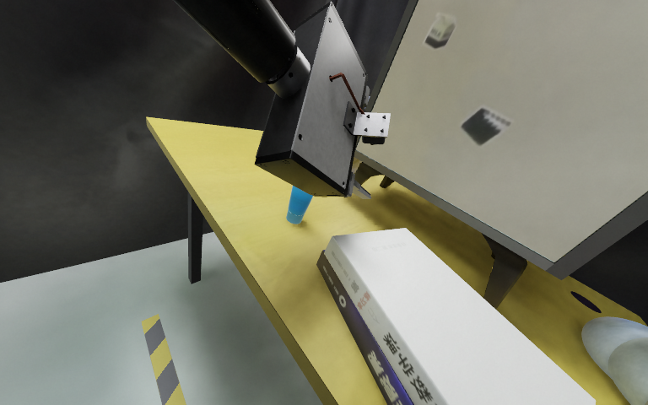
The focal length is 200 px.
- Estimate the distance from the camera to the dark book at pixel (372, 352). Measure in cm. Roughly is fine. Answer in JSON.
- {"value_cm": 20}
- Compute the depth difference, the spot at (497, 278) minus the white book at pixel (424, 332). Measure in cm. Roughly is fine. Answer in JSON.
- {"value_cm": 16}
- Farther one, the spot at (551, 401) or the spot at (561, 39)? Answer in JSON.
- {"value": "spot at (561, 39)"}
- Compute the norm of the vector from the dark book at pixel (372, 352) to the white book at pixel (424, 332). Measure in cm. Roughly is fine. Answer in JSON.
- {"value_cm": 6}
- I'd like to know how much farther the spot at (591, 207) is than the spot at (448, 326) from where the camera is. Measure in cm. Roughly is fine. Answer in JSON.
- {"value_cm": 4}
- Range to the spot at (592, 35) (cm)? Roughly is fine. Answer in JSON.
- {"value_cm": 23}
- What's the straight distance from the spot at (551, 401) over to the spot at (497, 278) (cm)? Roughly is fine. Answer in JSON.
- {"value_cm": 21}
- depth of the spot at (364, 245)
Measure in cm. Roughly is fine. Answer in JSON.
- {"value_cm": 27}
